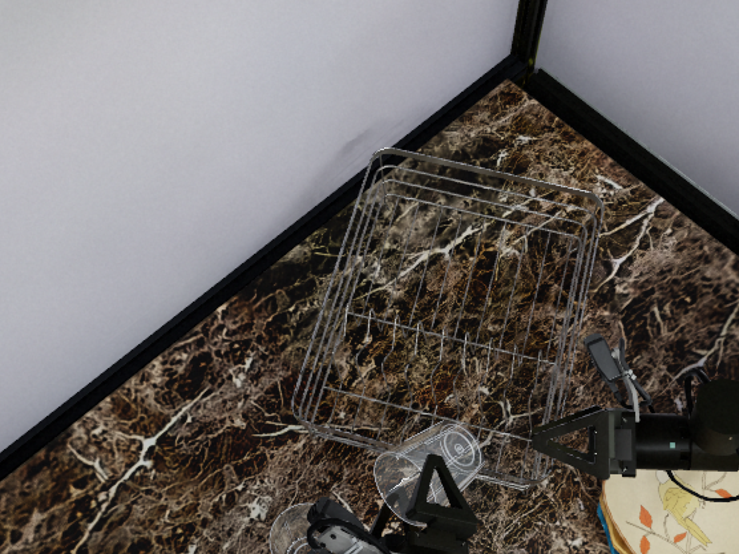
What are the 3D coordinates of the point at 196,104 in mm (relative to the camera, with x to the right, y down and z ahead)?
(-190, -189, 1244)

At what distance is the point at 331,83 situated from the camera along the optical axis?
4.680ft

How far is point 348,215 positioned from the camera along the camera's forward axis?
1.593m

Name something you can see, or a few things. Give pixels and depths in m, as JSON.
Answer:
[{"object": "metal wire dish rack", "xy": [525, 180], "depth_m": 1.492}]

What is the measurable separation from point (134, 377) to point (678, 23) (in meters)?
0.841

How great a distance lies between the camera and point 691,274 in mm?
1550

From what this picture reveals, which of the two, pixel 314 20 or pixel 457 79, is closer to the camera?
pixel 314 20

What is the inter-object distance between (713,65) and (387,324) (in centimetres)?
54.1

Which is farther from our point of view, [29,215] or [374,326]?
[374,326]

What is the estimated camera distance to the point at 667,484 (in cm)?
136.2

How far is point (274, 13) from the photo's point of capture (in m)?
1.235

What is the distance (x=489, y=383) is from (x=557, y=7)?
22.53 inches

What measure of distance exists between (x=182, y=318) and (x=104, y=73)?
51.3 cm

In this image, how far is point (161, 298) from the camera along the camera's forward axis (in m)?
1.488

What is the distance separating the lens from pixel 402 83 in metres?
1.565

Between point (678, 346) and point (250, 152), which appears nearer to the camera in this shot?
point (250, 152)

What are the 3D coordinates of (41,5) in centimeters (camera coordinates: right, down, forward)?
(-28.3, -23.4, 97.6)

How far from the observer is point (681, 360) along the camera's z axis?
1.490m
